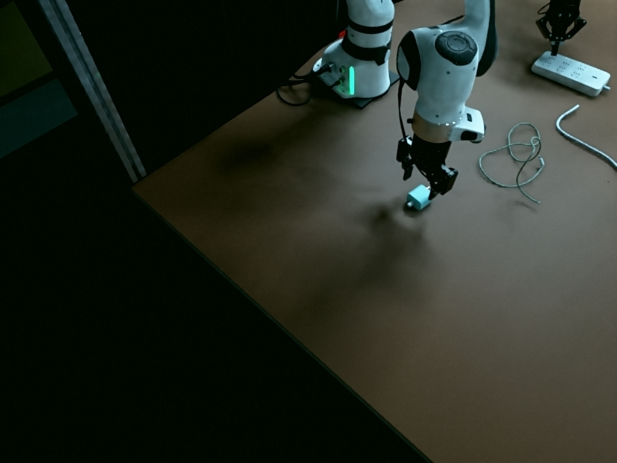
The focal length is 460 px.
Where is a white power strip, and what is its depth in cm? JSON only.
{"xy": [593, 78], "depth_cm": 124.2}
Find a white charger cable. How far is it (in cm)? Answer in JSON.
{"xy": [519, 186], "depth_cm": 102.6}
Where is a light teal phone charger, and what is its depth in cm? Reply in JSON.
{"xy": [420, 198], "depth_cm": 101.7}
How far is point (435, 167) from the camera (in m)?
0.92
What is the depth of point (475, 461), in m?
0.74
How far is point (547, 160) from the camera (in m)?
1.11
